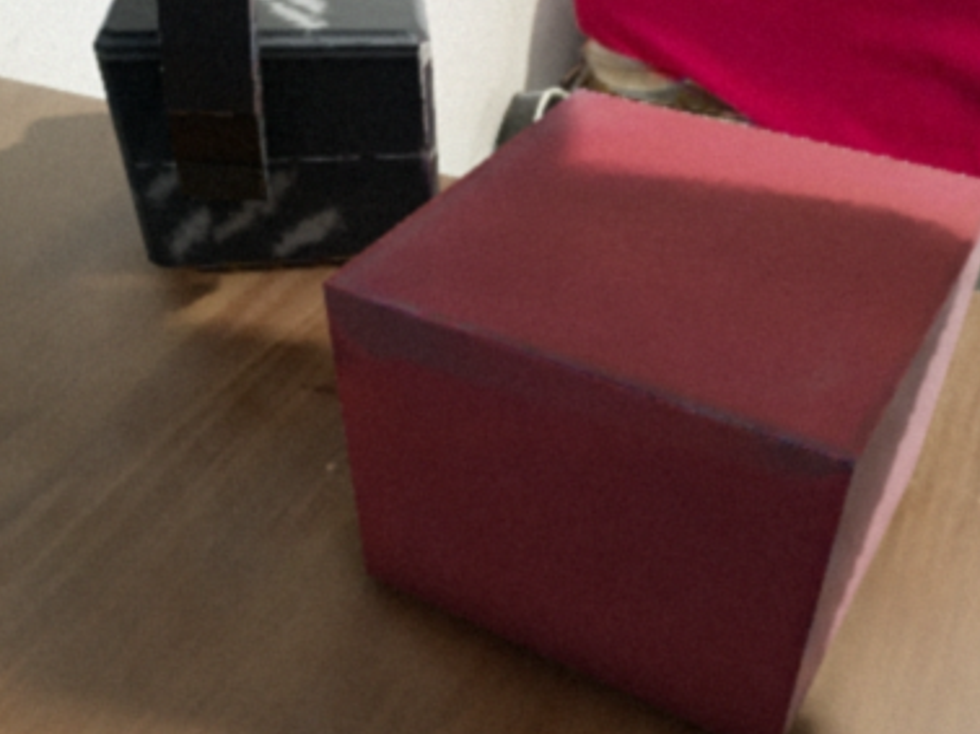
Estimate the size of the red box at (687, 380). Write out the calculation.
True size ~ 13.1 cm
Edges: (378, 240), (909, 482)
Size in pixels = sqrt((909 - 378)**2 + (482 - 240)**2) = 584 px
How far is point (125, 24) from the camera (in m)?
0.334
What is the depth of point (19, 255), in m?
0.394
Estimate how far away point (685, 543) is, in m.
0.211
